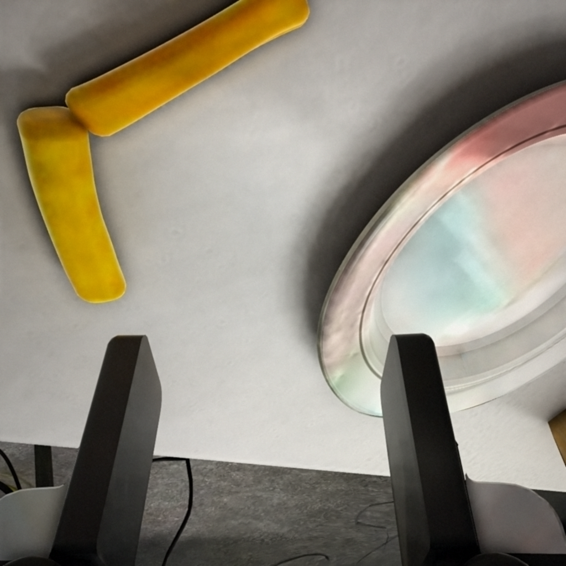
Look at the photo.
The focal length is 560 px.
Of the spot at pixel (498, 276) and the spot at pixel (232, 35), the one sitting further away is the spot at pixel (498, 276).
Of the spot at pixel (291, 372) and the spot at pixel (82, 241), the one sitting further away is the spot at pixel (291, 372).
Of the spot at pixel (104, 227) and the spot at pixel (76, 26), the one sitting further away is the spot at pixel (104, 227).
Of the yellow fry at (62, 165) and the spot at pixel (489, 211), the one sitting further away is the spot at pixel (489, 211).
